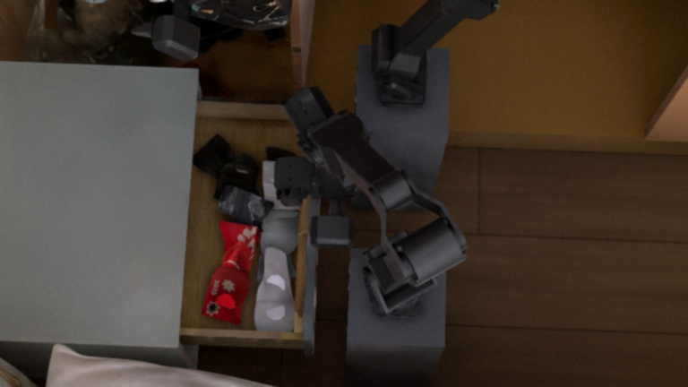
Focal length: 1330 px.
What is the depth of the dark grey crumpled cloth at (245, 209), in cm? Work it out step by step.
True size ≈ 7.6 cm
Endpoints: (219, 199), (265, 217)
Size in pixels = sqrt((265 - 219)^2 + (217 - 199)^2) = 49 px
Depth = focal length * true size / size in pixels = 1330 * 7.6 / 49 = 206.3 cm
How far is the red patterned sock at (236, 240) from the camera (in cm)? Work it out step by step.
True size ≈ 7.0 cm
Endpoints: (232, 267), (240, 224)
Size in pixels = sqrt((240 - 232)^2 + (267 - 224)^2) = 44 px
Depth = focal length * true size / size in pixels = 1330 * 7.0 / 44 = 211.6 cm
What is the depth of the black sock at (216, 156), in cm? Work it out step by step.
True size ≈ 6.0 cm
Endpoints: (202, 171), (228, 144)
Size in pixels = sqrt((228 - 202)^2 + (171 - 144)^2) = 37 px
Depth = focal length * true size / size in pixels = 1330 * 6.0 / 37 = 215.7 cm
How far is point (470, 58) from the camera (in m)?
2.379
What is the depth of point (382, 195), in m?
1.545
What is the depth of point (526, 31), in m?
2.395
